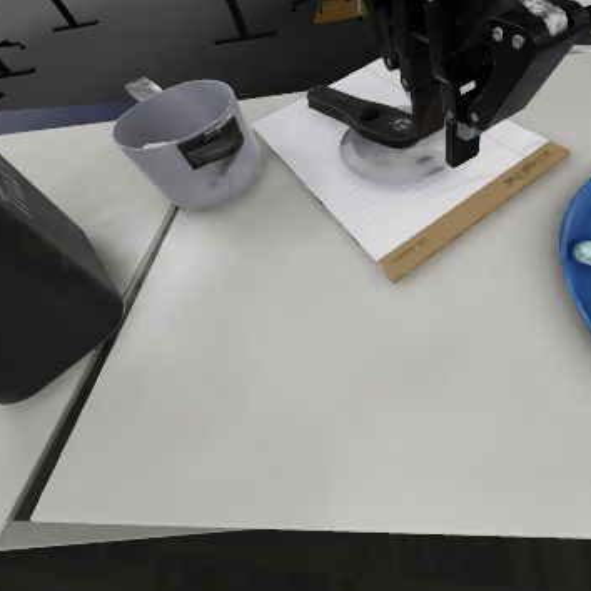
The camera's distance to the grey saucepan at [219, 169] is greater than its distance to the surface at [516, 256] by 9.5 centimeters.
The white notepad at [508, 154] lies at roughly 28.2 centimeters from the camera.
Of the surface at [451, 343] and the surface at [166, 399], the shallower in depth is the surface at [451, 343].
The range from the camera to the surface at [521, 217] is 25.8 centimeters.
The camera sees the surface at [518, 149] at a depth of 28.1 centimeters.
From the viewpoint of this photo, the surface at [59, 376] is 33.0 centimeters away.
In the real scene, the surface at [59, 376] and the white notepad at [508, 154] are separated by 42.4 centimeters, point to point.
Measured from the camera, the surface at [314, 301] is 28.8 centimeters away.
